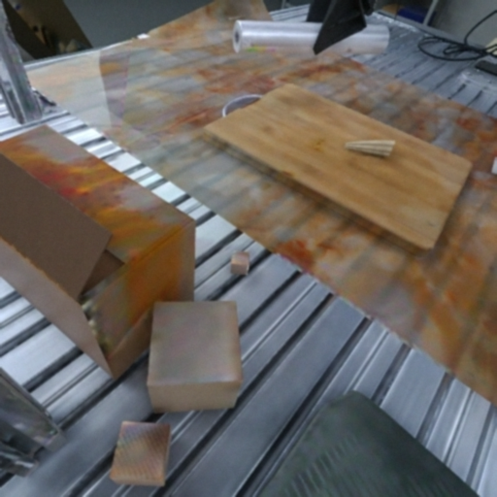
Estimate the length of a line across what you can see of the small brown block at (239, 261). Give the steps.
Real size ≈ 2.3 cm
Edge pixels: (238, 274), (241, 251)
Size in the image = √((241 − 238)² + (274 − 251)²) = 23 px
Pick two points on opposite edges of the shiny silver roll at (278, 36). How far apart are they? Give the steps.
Real size ≈ 12.7 cm
Edge pixels: (232, 36), (316, 36)
Size in the image = 316 − 232 = 84 px
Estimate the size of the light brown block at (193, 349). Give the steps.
Real size ≈ 7.9 cm
Edge pixels: (193, 301), (195, 410)
Size in the image = √((195 − 193)² + (410 − 301)²) = 109 px
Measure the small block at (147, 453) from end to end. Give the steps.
Real size ≈ 3.3 cm
Edge pixels: (115, 449), (168, 457)
Size in the image = √((168 − 115)² + (457 − 449)²) = 54 px
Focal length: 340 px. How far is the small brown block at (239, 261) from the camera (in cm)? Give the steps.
Depth = focal length × real size ÷ size in the image = 340 × 2.3 ÷ 23 = 34.0 cm
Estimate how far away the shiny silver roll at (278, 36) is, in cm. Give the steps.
Depth = focal length × real size ÷ size in the image = 340 × 12.7 ÷ 84 = 51.4 cm
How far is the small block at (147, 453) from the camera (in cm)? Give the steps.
Depth = focal length × real size ÷ size in the image = 340 × 3.3 ÷ 54 = 20.8 cm
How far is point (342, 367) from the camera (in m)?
0.289
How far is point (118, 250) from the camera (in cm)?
19.8
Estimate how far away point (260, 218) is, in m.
0.393
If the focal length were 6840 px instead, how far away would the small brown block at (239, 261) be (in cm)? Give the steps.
Depth = focal length × real size ÷ size in the image = 6840 × 2.3 ÷ 23 = 684.0 cm
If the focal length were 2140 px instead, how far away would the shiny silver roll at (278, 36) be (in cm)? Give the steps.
Depth = focal length × real size ÷ size in the image = 2140 × 12.7 ÷ 84 = 323.5 cm
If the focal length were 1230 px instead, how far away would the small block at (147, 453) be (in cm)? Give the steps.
Depth = focal length × real size ÷ size in the image = 1230 × 3.3 ÷ 54 = 75.2 cm
